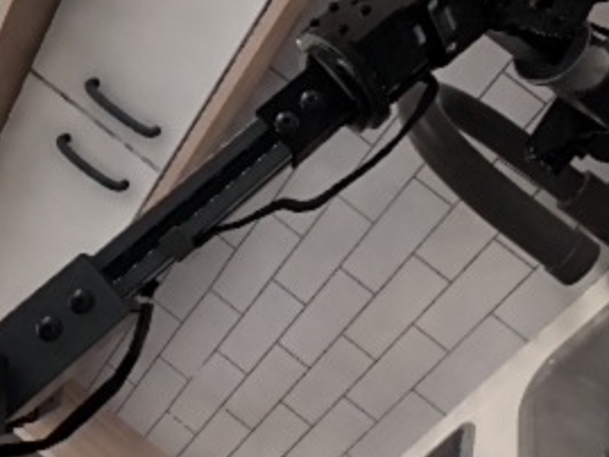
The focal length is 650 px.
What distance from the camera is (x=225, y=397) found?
2.042 feet

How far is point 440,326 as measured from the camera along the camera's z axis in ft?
1.73

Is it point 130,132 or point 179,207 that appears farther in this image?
point 130,132

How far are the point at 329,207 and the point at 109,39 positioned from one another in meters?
0.20

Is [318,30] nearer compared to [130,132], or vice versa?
[318,30]

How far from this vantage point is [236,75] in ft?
1.39

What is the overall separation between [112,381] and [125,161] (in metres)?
0.26

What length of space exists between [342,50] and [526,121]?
0.24m

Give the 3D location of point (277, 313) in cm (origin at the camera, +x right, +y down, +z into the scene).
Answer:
(-2.4, 7.1, 56.7)

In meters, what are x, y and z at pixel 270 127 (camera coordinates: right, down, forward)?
(-0.013, -0.039, 0.249)

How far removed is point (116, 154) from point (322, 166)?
155 millimetres

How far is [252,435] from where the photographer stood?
63.1cm

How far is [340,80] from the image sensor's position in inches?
9.62

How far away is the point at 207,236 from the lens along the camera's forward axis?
25.3cm

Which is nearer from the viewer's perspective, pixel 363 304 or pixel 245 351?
pixel 363 304

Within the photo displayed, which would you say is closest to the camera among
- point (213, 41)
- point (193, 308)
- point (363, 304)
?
point (213, 41)

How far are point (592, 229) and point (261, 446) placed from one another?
37.0 centimetres

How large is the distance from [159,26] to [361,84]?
23.0 cm

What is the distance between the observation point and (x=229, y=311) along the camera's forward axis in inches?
22.90

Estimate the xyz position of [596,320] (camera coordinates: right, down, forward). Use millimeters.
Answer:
(186, 57, 424)

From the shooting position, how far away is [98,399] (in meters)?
0.26

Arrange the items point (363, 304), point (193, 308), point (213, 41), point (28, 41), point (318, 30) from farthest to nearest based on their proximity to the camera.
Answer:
point (193, 308), point (363, 304), point (28, 41), point (213, 41), point (318, 30)

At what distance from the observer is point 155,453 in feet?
2.20
